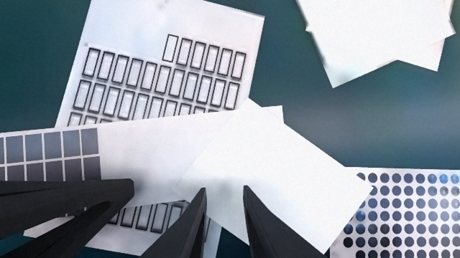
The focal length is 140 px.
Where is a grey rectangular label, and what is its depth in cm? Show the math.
Pixel: (90, 136)
Edge pixels: (88, 128), (90, 154)
Apparent size = sqrt((90 - 88)^2 + (154 - 128)^2) = 26 px
Physical size: about 2.4 cm
Depth = focal length * physical size / apparent size = 140 * 2.4 / 26 = 12.9 cm
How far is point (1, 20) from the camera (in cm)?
13.6
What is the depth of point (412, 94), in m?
0.153
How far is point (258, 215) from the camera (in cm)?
6.6
